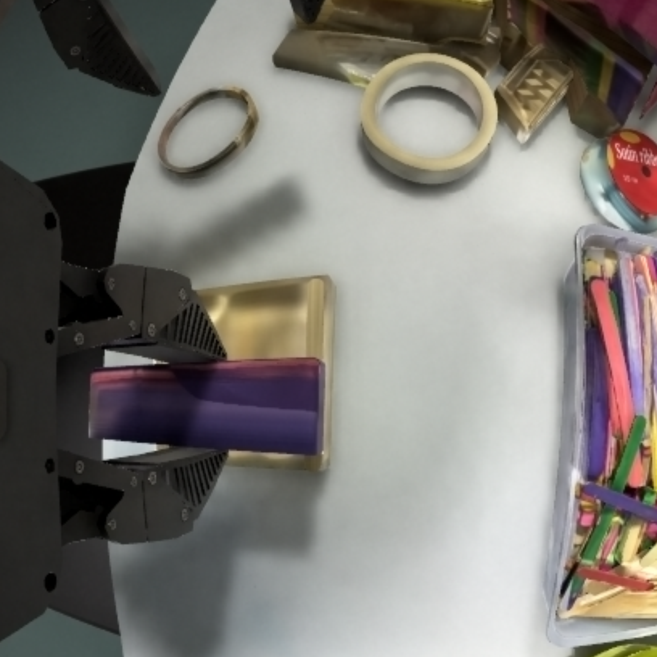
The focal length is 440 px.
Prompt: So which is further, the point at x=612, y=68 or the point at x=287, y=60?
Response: point at x=287, y=60

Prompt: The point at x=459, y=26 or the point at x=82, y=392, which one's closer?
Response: point at x=459, y=26

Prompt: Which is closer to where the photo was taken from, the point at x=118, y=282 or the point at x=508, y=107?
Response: point at x=118, y=282

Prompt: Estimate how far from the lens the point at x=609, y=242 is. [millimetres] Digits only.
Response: 232

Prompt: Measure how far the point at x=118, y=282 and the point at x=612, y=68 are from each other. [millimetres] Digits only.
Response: 355

